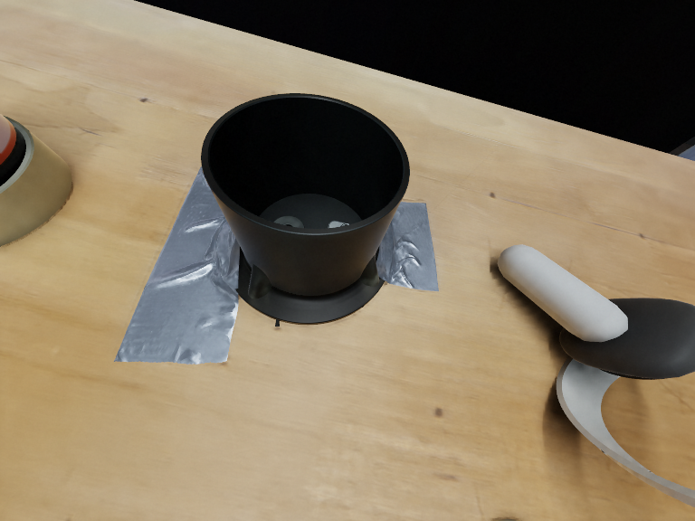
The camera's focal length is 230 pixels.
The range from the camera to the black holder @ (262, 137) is 11.3cm.
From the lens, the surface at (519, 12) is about 37.2cm away.
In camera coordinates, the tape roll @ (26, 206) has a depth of 12.0cm.
